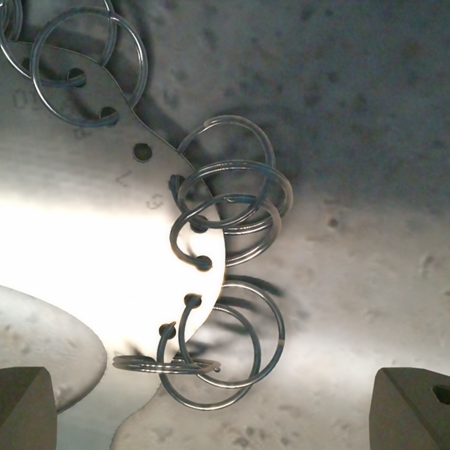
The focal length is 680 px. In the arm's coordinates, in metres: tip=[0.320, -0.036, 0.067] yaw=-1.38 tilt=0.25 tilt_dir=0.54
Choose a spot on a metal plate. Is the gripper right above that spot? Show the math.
Metal plate: at (14, 135)
Spot straight below the gripper: (236, 267)
Error right in the image: about -0.044 m
Error up in the image: about 0.029 m
Image right, in the arm's axes = (cos(yaw), sin(yaw)) = (cos(-1.38), sin(-1.38)) = (0.190, -0.982)
Image up, in the arm's axes = (-sin(yaw), cos(yaw)) = (0.982, 0.190)
Move = error right * image right + error up * image up = -0.044 * (0.190, -0.982) + 0.029 * (0.982, 0.190) = (0.020, 0.049) m
Target = tip + move = (0.320, -0.036) + (0.020, 0.049) = (0.340, 0.013) m
Length of the move = sqrt(0.020^2 + 0.049^2) = 0.053 m
Lined up (within 0.02 m)? 0.053 >= 0.02, so no
